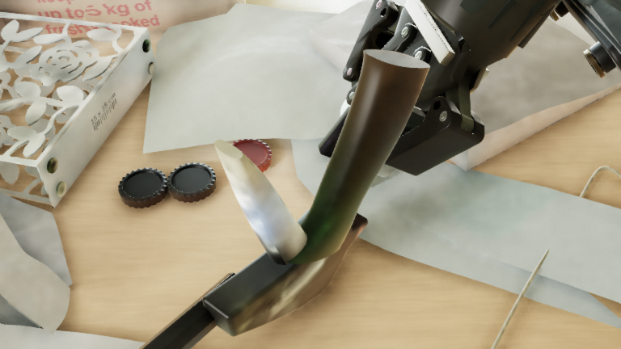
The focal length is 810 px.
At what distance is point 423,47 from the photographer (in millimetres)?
461

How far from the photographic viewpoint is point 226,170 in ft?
1.157

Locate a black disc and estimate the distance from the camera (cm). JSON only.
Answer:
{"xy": [154, 185], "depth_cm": 52.5}

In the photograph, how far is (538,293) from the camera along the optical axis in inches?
17.72

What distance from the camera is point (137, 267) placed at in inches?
19.02

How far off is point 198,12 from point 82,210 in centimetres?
21.5

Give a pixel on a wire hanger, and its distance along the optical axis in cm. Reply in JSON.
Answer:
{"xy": [542, 259], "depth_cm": 46.3}

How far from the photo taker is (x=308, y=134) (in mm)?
549

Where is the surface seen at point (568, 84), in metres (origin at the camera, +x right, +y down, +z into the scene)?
(0.183, -0.064, 0.573)

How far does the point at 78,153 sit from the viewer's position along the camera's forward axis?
1.758 feet

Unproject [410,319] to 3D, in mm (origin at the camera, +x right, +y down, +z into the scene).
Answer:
(55, 80, 445)

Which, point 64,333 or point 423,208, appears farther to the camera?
point 423,208

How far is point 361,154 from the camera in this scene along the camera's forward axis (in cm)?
40.3

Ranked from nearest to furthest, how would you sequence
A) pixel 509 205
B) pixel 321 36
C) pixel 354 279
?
pixel 354 279
pixel 509 205
pixel 321 36

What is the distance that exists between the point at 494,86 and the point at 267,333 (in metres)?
0.238

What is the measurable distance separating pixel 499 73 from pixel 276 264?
24.8 centimetres

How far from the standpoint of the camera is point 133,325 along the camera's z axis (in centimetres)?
45.2

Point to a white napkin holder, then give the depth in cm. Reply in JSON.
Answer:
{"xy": [98, 112], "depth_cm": 55.0}

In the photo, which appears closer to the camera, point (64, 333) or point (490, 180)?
point (64, 333)

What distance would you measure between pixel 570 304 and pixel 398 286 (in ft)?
0.311
